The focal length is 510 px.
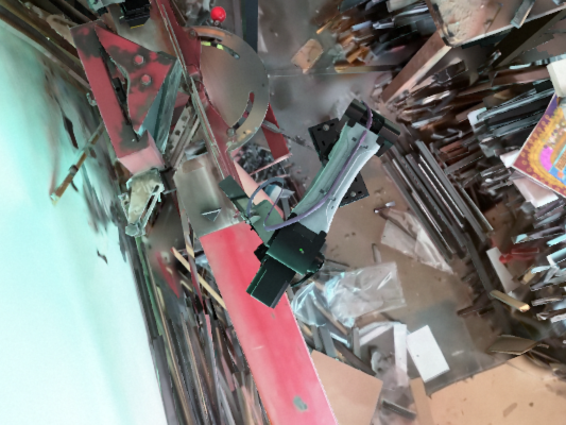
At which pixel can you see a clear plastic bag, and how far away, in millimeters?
(352, 293), 2077 millimeters

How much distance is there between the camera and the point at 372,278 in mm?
2092

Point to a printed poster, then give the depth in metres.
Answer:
[552, 133], 1.597 metres

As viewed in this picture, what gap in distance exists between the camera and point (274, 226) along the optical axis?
75.5cm

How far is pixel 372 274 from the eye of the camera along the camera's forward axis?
6.872 ft

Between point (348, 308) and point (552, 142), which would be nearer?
point (552, 142)

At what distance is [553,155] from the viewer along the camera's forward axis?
1.589 meters

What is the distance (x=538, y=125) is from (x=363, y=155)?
1.088m

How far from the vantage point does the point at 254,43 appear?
1.861 metres

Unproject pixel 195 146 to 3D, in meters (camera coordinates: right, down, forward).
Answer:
(-0.209, -0.159, 1.223)

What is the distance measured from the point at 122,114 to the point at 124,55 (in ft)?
0.391

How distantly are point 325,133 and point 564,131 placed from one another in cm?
87.0

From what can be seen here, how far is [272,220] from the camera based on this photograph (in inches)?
36.65

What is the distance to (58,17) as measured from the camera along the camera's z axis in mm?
1233

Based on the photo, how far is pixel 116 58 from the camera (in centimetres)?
104.6

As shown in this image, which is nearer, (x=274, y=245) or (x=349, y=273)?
(x=274, y=245)

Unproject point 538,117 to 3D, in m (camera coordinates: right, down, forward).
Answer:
(0.820, -0.305, 1.615)

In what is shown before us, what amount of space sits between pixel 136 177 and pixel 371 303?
1.224 meters

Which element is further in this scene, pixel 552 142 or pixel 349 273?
pixel 349 273
